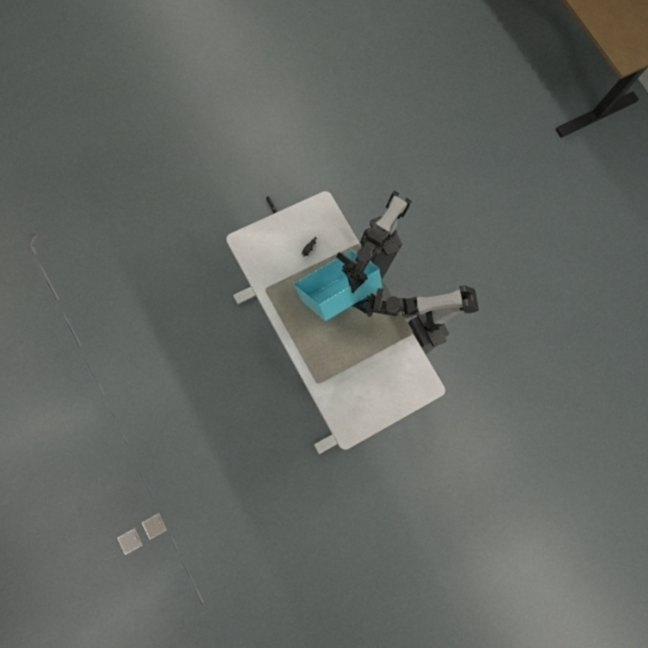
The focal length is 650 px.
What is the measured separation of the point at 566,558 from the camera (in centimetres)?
343.7

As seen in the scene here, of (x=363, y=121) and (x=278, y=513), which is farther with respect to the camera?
(x=363, y=121)

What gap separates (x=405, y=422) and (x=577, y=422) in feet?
3.255

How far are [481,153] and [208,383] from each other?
7.270 ft

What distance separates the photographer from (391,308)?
2.637m

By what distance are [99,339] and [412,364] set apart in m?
1.708

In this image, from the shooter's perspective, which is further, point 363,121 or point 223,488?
point 363,121

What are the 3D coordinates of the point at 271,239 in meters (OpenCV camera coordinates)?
(-0.240, -0.387, 2.983)

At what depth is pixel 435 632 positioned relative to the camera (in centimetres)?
325.9

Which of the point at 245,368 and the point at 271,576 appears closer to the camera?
the point at 271,576

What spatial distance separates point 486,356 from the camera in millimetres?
3707

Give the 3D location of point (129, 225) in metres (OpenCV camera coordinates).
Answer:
(-1.106, -0.562, 3.685)

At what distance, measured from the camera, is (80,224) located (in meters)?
3.653

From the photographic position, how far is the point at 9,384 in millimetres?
3363

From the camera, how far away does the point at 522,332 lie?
3775 millimetres

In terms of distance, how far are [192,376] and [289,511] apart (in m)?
0.879

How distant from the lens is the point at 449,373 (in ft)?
11.984
